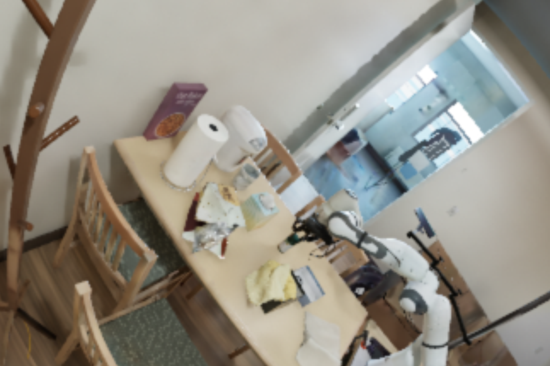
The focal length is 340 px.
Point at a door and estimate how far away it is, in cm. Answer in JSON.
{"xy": [395, 67], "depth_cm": 226.2}
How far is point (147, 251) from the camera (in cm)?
95.0
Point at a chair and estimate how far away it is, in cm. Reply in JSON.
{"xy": [283, 157], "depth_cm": 195.1}
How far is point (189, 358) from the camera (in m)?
1.288
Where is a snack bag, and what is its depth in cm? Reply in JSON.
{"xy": [222, 210], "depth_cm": 126.0}
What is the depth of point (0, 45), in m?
0.495
